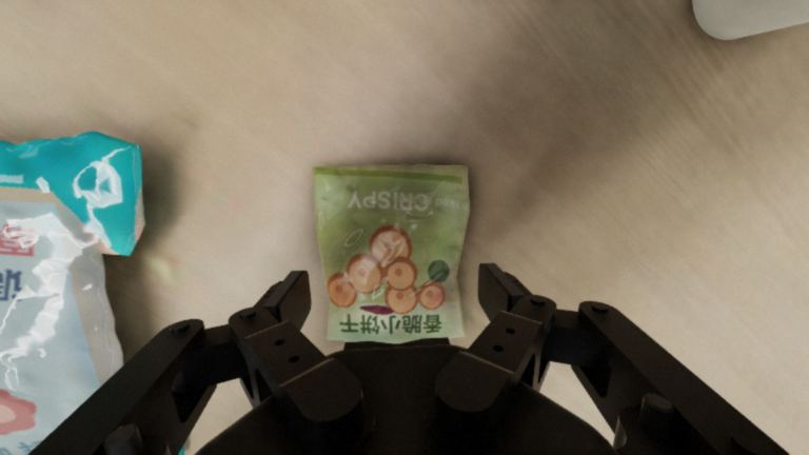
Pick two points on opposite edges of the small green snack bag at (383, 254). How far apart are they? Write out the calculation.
Actual span ≈ 8.4 cm
Edge pixels: (320, 255), (461, 253)
Span in the image = √((461 - 320)² + (255 - 253)²) = 141 px
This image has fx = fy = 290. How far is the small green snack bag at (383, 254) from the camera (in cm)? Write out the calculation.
Distance from the camera = focal length × actual span / span in the image = 290 × 8.4 / 141 = 17.3 cm
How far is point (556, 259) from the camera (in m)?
0.20
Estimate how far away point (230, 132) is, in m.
0.17
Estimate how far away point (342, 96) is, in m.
0.17
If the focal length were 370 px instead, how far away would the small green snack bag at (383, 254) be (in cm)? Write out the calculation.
Distance from the camera = focal length × actual span / span in the image = 370 × 8.4 / 141 = 22.0 cm
